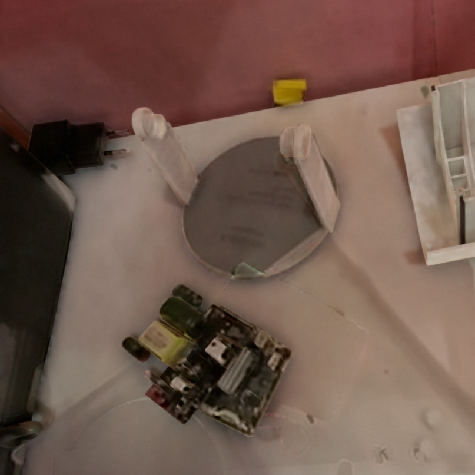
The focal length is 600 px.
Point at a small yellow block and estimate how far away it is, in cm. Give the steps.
Location: (295, 89)
Edge pixels: (288, 80), (291, 105)
Size in the image = sqrt((291 - 288)**2 + (105 - 80)**2) = 25 px
True size ~ 1.6 cm
Depth = focal length * true size / size in the image = 600 * 1.6 / 25 = 38.4 cm
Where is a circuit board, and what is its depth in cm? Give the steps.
Location: (221, 385)
Edge pixels: (143, 333), (269, 401)
Size in the image = sqrt((269 - 143)**2 + (401 - 333)**2) = 143 px
True size ~ 7.8 cm
Depth = focal length * true size / size in the image = 600 * 7.8 / 143 = 32.7 cm
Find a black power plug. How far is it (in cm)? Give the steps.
Location: (53, 144)
Edge pixels: (76, 124), (82, 168)
Size in the image = sqrt((82 - 76)**2 + (168 - 124)**2) = 44 px
True size ~ 3.1 cm
Depth = focal length * true size / size in the image = 600 * 3.1 / 44 = 42.3 cm
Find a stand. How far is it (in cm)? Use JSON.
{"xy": [287, 202], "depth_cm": 36.6}
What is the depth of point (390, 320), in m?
0.327
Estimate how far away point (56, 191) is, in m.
0.401
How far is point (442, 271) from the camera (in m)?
0.331
